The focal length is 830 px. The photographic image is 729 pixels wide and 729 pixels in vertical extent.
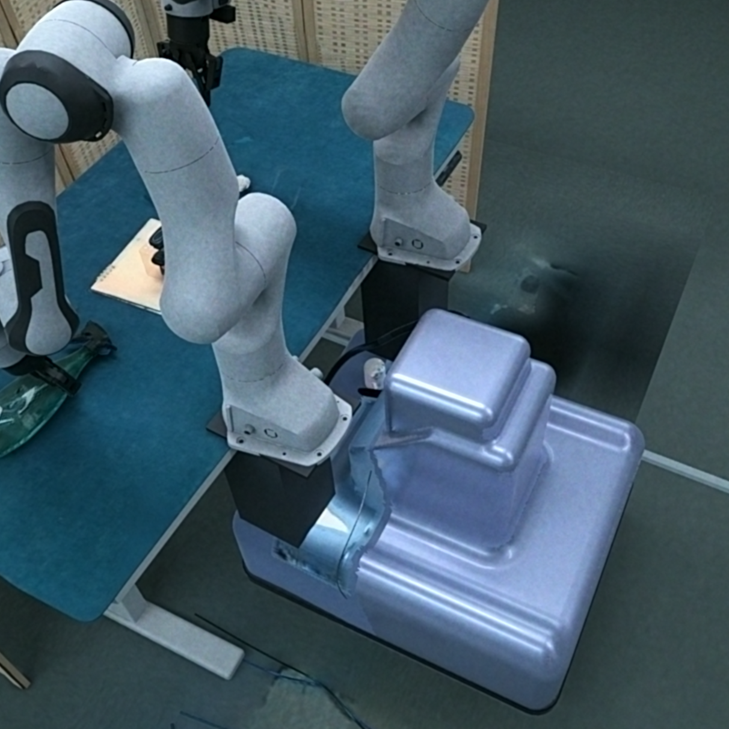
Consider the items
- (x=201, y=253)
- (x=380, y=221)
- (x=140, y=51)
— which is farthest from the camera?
(x=140, y=51)

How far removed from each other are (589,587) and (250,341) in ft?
2.73

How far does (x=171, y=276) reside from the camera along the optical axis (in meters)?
1.08

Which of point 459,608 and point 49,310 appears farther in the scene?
point 459,608

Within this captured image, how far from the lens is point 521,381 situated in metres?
1.48

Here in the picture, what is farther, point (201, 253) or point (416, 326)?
point (416, 326)

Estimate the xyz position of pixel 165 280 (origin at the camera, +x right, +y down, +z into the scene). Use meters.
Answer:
(-0.261, -0.110, 1.094)

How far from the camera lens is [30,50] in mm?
888

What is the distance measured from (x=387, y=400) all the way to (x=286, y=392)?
0.21m

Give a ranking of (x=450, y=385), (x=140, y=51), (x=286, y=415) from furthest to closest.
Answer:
1. (x=140, y=51)
2. (x=450, y=385)
3. (x=286, y=415)

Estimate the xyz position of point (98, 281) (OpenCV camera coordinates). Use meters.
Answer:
(-0.519, -0.163, 1.632)

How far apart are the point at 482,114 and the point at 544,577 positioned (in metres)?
1.23

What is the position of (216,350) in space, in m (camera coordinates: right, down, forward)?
(-0.223, -0.021, 1.255)

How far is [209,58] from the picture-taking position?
4.865 ft

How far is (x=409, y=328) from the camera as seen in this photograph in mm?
1637

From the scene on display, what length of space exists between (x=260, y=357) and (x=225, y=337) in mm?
60

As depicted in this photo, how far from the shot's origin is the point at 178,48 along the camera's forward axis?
1.50m

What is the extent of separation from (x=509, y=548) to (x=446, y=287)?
0.58m

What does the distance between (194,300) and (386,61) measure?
1.760 feet

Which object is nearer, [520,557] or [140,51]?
[520,557]

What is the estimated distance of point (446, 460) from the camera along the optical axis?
146.0cm

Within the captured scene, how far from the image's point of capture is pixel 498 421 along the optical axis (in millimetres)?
1396

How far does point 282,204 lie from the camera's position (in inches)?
46.85
